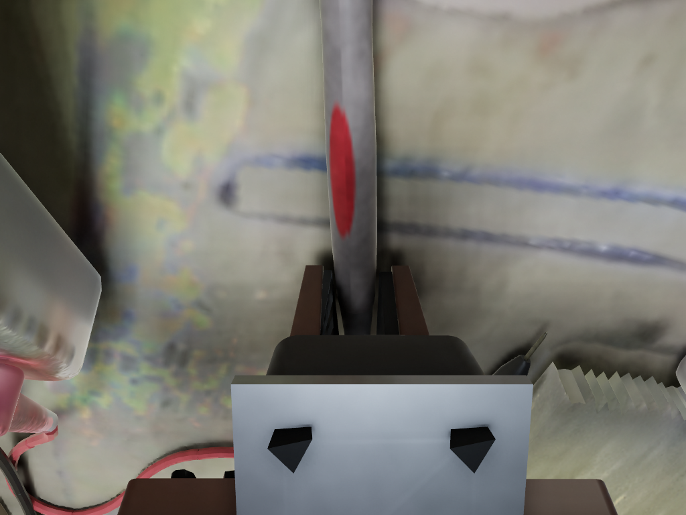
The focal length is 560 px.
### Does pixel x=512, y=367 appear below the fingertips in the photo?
yes

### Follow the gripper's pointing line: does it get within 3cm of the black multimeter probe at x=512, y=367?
no

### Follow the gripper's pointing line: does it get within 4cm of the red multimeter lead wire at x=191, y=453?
no

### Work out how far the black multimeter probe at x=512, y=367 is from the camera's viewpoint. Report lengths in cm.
16.2

